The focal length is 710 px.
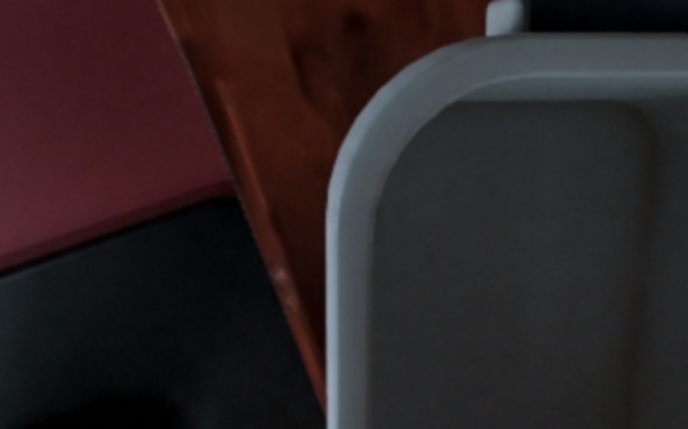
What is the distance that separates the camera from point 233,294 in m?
0.961

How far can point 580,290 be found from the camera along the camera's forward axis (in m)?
0.282

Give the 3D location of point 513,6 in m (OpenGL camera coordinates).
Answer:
(0.032, 0.039, -0.134)

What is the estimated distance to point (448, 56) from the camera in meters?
0.127

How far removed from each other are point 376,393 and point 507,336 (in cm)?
5.7

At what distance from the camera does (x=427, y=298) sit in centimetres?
27.3

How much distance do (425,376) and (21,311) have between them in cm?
79.6

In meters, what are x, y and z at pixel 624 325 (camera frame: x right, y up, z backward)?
(0.114, -0.045, -0.288)

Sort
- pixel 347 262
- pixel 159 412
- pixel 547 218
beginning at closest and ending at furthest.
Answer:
pixel 347 262, pixel 547 218, pixel 159 412

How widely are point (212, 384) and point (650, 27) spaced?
917 millimetres

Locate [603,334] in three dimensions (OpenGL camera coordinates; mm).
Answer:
(106, -49, -287)

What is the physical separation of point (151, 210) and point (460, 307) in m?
0.777

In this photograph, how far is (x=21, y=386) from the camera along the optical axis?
0.953 metres

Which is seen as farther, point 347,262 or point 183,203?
point 183,203

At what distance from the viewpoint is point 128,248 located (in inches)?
36.55

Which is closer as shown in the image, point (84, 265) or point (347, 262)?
point (347, 262)

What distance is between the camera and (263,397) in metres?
1.001

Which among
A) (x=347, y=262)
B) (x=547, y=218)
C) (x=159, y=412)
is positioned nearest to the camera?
(x=347, y=262)

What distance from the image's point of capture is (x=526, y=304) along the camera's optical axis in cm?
28.0

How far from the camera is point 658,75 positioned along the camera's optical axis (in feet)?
0.438

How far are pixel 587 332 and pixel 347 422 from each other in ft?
0.579

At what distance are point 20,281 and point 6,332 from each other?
75 millimetres

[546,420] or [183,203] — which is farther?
[183,203]
